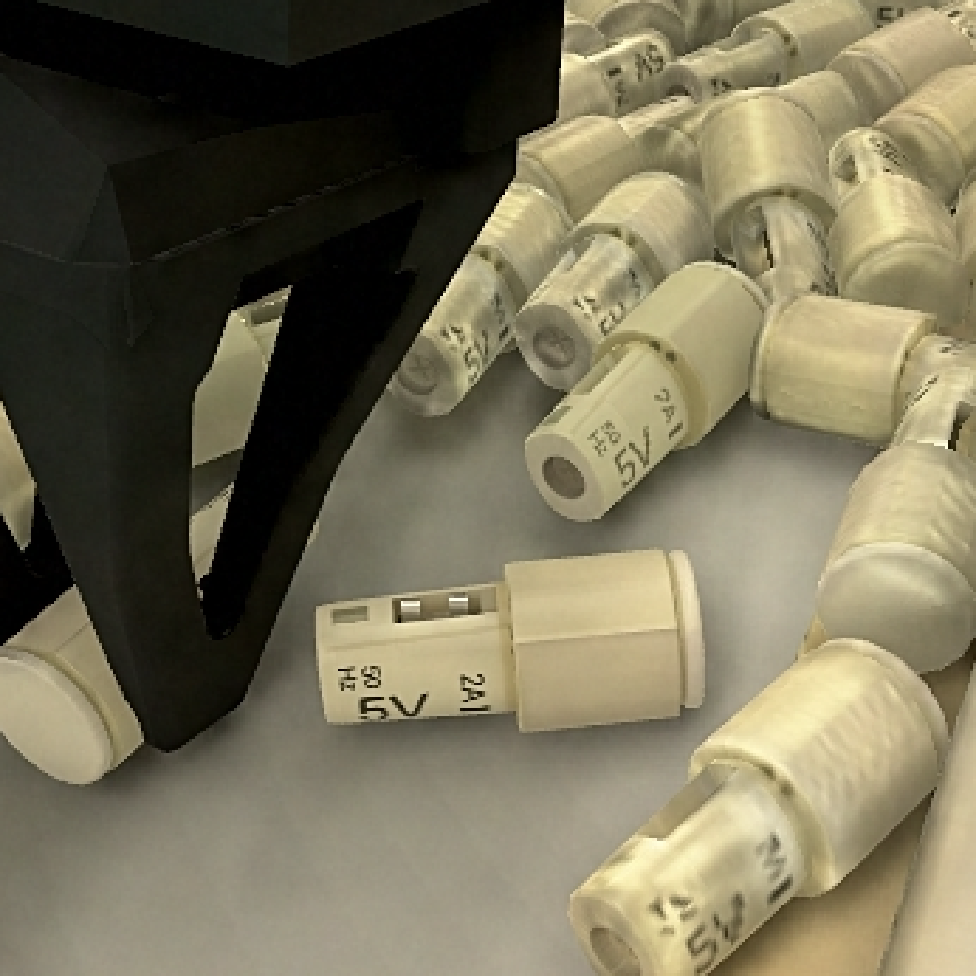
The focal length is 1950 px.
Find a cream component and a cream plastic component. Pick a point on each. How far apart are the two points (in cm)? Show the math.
Cream component: pixel (658, 926), depth: about 18.6 cm
Cream plastic component: pixel (49, 661), depth: about 22.0 cm
Offset across the image: about 7.1 cm
Depth offset = 22.0 - 18.6 = 3.4 cm
Total distance = sqrt(offset across the image^2 + depth offset^2) = sqrt(7.1^2 + 3.4^2) = 7.9 cm
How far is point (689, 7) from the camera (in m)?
0.368
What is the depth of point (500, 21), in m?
0.192
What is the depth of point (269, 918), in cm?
21.3
